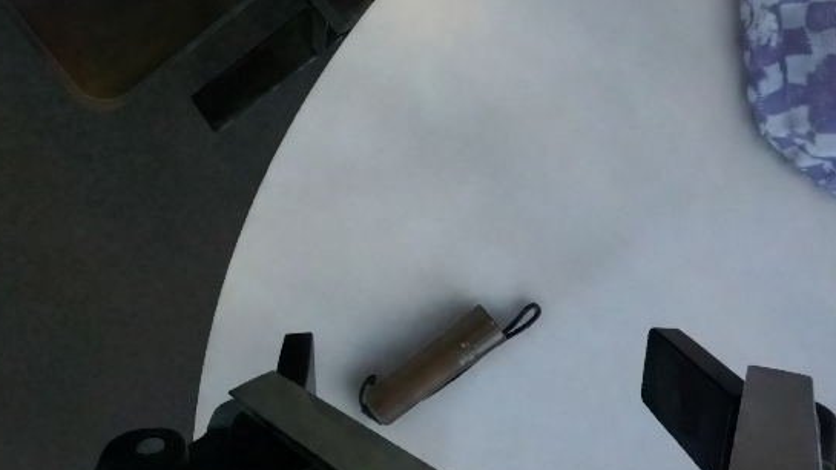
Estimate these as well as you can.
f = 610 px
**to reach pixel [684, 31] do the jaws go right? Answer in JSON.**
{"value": true}

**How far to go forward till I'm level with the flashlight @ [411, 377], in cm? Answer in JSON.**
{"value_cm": 17.1}

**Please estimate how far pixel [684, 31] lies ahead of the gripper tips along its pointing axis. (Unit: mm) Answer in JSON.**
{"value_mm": 228}

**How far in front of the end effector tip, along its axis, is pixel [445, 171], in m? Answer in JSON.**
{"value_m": 0.211}

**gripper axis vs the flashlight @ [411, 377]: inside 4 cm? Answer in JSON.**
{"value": false}

